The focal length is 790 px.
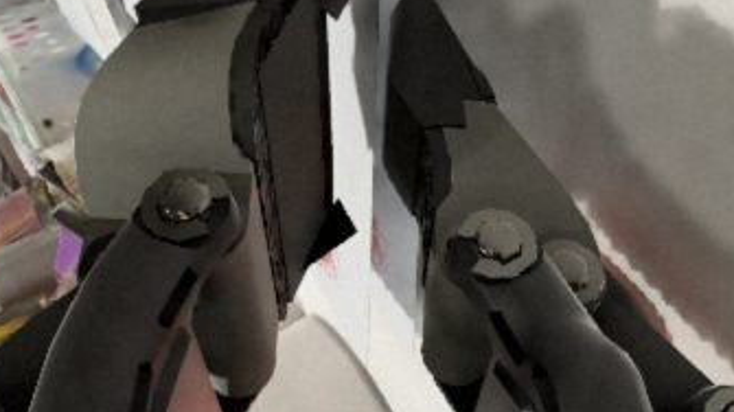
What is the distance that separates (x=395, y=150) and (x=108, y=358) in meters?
0.060

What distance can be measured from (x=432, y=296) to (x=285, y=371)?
261 mm

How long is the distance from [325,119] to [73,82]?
412mm

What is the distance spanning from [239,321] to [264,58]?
0.102 ft

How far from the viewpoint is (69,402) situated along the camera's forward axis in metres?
0.067

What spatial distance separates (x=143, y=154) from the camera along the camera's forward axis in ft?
0.286

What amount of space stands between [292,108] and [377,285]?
0.521 feet

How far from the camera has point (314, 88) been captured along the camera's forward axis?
0.349 feet

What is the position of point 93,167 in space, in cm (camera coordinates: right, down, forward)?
(-3.1, -0.4, 8.9)

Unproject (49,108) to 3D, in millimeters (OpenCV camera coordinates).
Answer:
(-193, -60, 482)

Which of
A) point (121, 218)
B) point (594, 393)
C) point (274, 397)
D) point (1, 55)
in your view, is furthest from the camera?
point (1, 55)

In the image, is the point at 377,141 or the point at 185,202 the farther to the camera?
the point at 377,141

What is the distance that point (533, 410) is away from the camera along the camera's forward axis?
0.074 m

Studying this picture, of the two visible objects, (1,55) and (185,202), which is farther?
(1,55)

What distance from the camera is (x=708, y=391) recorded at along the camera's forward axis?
86mm

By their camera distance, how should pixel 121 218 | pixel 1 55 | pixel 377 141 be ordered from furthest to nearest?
pixel 1 55, pixel 377 141, pixel 121 218

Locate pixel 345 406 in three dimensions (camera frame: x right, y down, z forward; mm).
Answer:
(-9, 84, 338)

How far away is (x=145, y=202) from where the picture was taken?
7.9 cm

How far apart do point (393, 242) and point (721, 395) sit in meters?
0.141

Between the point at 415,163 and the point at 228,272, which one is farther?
the point at 415,163

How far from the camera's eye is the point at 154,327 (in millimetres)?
73

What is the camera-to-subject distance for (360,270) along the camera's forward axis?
0.192m

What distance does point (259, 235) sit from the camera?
0.313 feet
